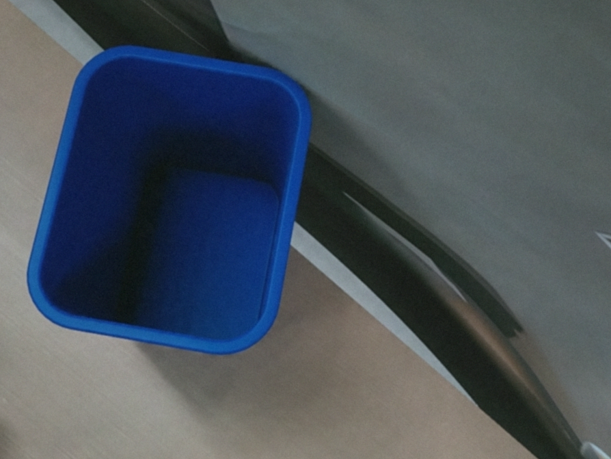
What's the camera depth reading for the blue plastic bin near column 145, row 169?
~93.3 cm
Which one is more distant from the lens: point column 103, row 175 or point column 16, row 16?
point column 16, row 16
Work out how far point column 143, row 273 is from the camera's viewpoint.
~92.3 cm
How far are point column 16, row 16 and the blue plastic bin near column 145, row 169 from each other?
~24.9 cm
